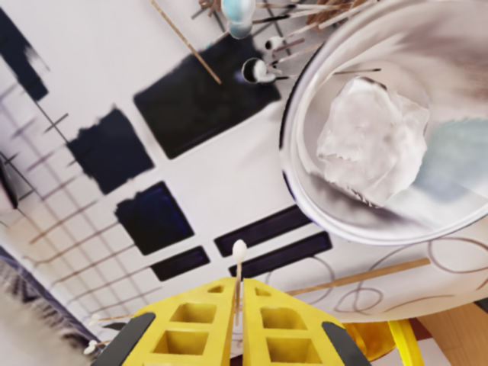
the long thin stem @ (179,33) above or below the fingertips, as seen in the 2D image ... Above.
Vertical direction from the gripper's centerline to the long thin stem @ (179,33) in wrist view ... Up.
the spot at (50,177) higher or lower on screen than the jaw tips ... Higher.
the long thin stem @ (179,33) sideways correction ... Left by 28 mm.
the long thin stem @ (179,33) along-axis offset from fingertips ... 54 mm.
